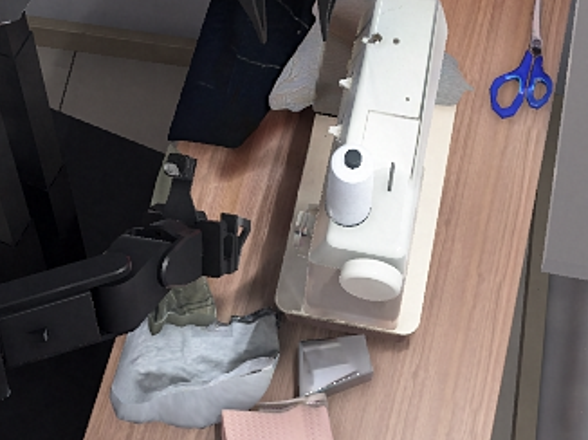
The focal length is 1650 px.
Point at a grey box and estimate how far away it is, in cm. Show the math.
Position in the image: (332, 363)
Edge pixels: (299, 369), (371, 362)
Apparent size = sqrt((371 - 299)**2 + (369 - 362)**2) = 72 px
Real size ~ 8.6 cm
Distance from the camera = focal length * real size / apparent size = 1650 * 8.6 / 72 = 197.1 cm
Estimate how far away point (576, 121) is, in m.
1.18
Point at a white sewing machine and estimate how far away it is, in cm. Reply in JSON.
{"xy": [404, 146], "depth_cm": 185.3}
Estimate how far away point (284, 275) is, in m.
2.00
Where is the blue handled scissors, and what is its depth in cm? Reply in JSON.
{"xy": [536, 26], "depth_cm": 224.7}
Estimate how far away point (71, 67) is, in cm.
308.2
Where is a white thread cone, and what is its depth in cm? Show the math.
Position in the image: (354, 183)
Edge pixels: (328, 183), (373, 187)
Apparent size = sqrt((373 - 328)**2 + (187 - 183)**2) = 45 px
Real size ~ 4.7 cm
Distance from the camera = focal length * real size / apparent size = 1650 * 4.7 / 45 = 172.3 cm
